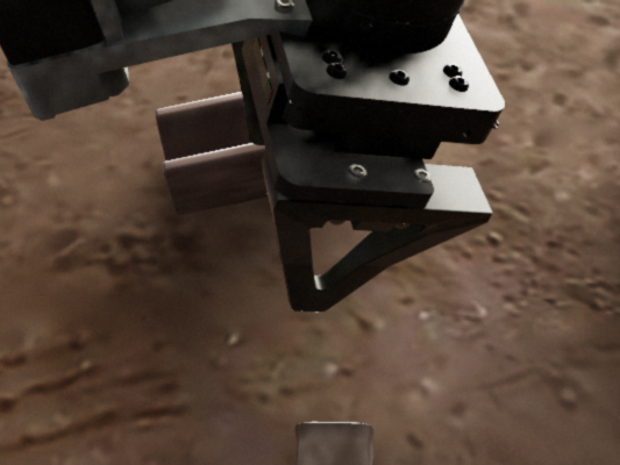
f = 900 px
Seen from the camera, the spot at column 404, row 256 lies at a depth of 29 centimetres.
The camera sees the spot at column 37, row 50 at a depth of 26 centimetres.
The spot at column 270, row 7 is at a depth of 26 centimetres.
